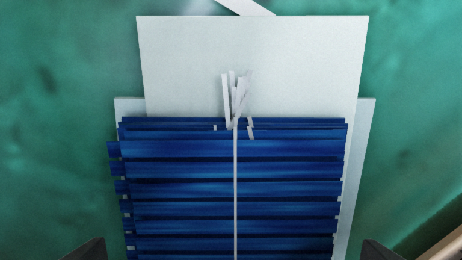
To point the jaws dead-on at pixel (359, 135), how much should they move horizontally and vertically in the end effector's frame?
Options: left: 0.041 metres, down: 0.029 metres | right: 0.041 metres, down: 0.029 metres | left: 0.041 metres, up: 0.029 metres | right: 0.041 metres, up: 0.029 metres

right: 0.041 metres, up: 0.029 metres

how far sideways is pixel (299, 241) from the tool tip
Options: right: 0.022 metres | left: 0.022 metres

right: 0.022 metres

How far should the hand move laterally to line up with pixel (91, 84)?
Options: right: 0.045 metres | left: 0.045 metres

left: 0.045 metres

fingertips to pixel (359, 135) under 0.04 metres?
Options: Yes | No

No

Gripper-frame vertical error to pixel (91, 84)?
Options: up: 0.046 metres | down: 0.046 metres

up: 0.046 metres

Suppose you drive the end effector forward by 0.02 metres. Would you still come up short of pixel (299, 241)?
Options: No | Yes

No

